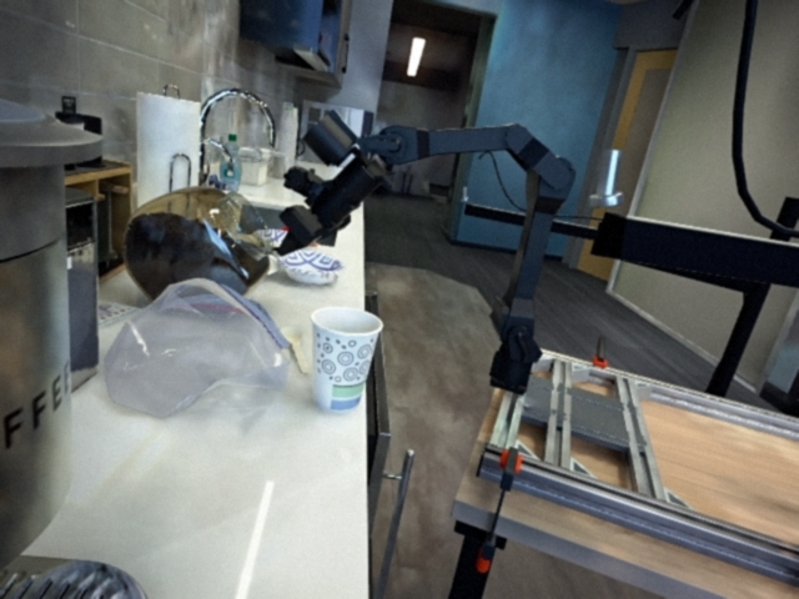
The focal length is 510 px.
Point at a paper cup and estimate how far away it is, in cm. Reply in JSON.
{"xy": [351, 331], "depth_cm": 66.3}
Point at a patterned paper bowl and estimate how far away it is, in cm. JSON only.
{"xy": [307, 268], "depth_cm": 117.3}
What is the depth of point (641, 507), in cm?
64.8
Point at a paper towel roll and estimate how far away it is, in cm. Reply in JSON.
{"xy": [160, 142], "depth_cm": 114.3}
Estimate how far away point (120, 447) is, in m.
0.503
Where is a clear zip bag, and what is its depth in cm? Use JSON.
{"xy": [150, 371], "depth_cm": 57.9}
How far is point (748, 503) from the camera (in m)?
0.759
